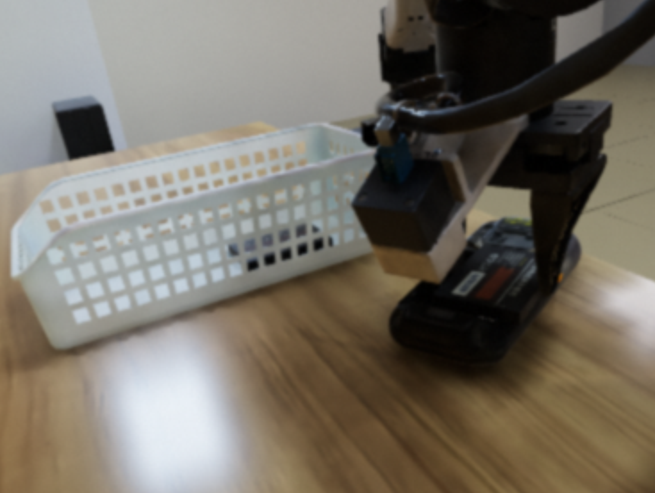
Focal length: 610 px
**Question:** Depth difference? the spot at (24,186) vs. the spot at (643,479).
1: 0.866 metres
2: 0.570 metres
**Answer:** 2

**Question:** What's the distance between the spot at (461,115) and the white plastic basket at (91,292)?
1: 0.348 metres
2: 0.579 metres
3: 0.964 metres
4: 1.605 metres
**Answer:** 1

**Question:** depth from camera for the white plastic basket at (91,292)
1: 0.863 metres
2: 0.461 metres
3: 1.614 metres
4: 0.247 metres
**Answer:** 2

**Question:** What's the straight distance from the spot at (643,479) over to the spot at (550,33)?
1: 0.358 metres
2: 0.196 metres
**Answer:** 2

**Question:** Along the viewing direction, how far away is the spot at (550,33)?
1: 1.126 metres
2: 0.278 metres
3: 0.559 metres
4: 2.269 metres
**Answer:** 2

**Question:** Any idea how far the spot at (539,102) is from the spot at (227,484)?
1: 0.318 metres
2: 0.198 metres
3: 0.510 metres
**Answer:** 2

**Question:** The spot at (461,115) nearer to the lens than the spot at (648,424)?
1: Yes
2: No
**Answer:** 1

